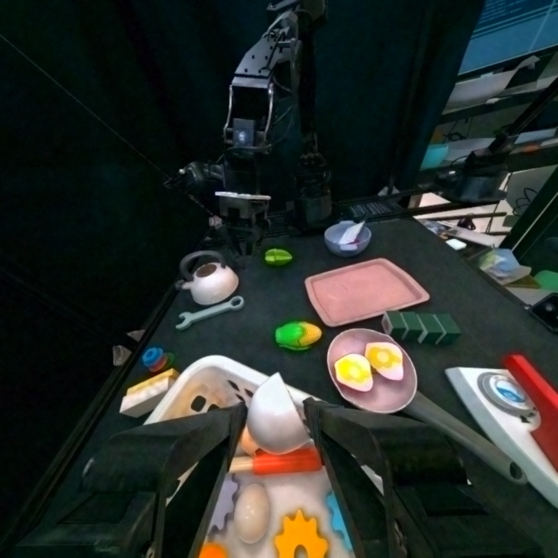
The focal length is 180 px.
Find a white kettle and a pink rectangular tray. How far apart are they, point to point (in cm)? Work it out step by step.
White kettle: pixel (211, 293), depth ≈ 41.4 cm
Pink rectangular tray: pixel (365, 286), depth ≈ 39.6 cm
Gap across the image ≈ 35.5 cm
Depth gap = 41.4 − 39.6 = 1.8 cm
Total distance = √(gap across the image² + depth gap²) = √(35.5² + 1.8²) = 35.5 cm
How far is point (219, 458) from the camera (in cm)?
8.1
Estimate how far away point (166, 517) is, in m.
0.06
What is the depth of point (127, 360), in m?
0.35
